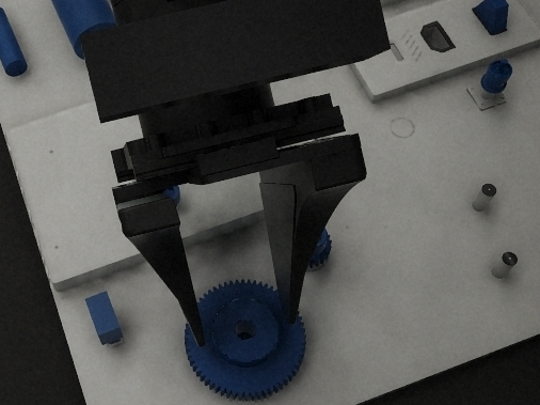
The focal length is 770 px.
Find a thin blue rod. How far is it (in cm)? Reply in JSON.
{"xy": [10, 45], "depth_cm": 49.1}
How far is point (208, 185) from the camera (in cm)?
43.6
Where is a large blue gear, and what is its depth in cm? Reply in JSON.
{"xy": [283, 356], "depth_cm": 39.2}
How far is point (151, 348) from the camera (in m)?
0.41
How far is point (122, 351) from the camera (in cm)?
40.9
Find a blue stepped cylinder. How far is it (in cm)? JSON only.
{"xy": [503, 71], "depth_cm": 44.3}
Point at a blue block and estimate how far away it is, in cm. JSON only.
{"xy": [100, 309], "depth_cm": 39.2}
